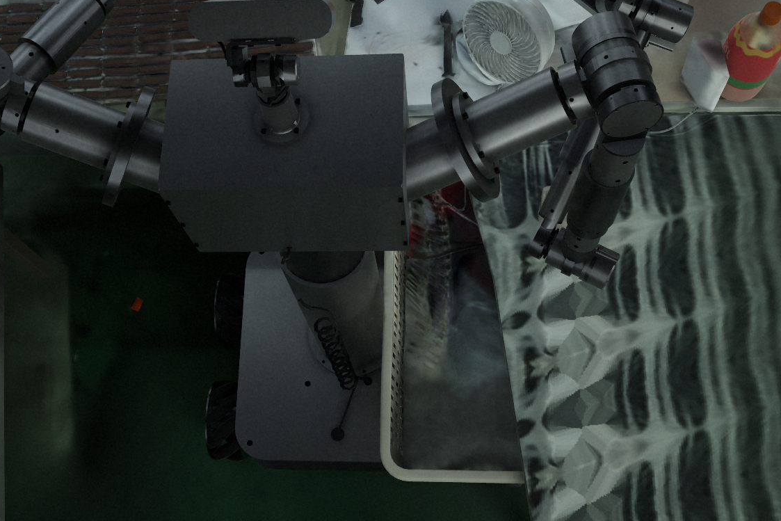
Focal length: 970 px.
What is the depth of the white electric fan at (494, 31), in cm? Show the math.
Physical size ≈ 16.4 cm
Edges: (464, 16), (548, 59)
Size in the image = √((548 − 464)² + (59 − 16)²) = 94 px
Distance from the camera = focal length × physical size / size in the image = 970 × 16.4 / 94 = 169.2 cm
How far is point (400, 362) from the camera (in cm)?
177.4
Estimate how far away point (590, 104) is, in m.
1.15
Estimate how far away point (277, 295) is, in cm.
212.1
